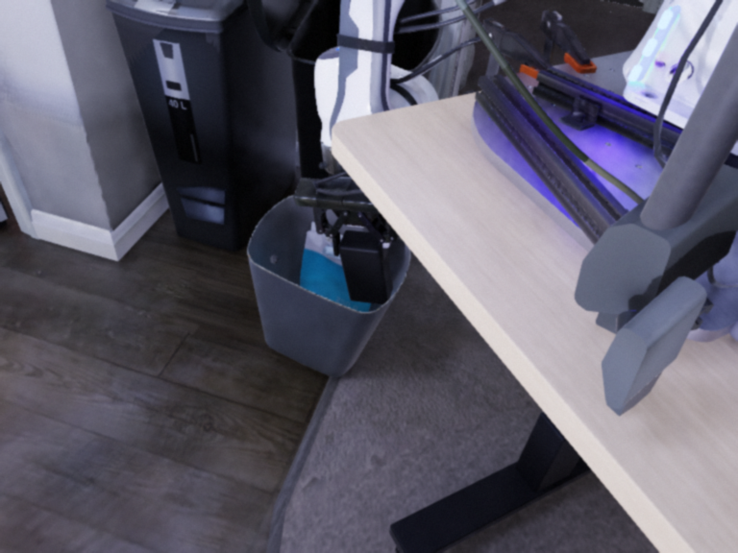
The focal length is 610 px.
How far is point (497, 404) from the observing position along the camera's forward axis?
1.26 metres

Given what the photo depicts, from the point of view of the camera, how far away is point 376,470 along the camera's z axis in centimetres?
113.7

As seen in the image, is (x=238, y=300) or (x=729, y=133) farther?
(x=238, y=300)

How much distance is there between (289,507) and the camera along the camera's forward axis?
1.08m

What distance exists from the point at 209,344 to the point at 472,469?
0.61 metres

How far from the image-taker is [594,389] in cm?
39.1

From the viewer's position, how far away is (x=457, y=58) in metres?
1.47

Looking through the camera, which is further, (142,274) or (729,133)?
(142,274)

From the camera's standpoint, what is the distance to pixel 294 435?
1183 millimetres

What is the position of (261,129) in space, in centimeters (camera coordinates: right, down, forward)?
(-25.2, -34.7, 143.4)

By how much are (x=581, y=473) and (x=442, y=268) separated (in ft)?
2.54

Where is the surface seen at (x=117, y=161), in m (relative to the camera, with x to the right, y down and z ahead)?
(-0.571, -0.261, 1.385)

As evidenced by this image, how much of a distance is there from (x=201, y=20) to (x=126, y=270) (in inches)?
25.49

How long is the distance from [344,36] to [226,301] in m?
0.84

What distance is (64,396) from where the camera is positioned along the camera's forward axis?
120.8cm

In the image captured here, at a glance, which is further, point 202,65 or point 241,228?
point 241,228

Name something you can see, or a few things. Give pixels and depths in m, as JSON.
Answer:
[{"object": "black rectangular box", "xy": [360, 257], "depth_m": 1.044}]

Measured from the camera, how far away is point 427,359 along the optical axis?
4.378 ft
